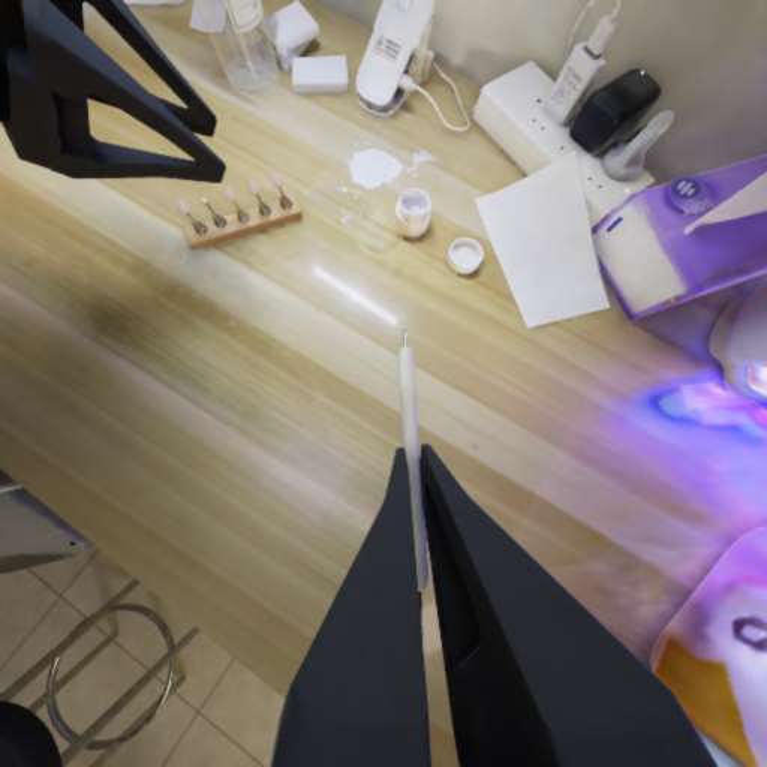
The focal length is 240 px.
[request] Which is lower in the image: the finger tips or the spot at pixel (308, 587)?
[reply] the spot at pixel (308, 587)
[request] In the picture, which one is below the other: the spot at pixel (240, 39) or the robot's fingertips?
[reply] the robot's fingertips
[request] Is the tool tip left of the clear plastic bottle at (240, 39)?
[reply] no
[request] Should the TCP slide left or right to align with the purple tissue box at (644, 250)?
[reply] right
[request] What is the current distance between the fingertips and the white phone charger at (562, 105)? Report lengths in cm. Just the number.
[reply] 36.5
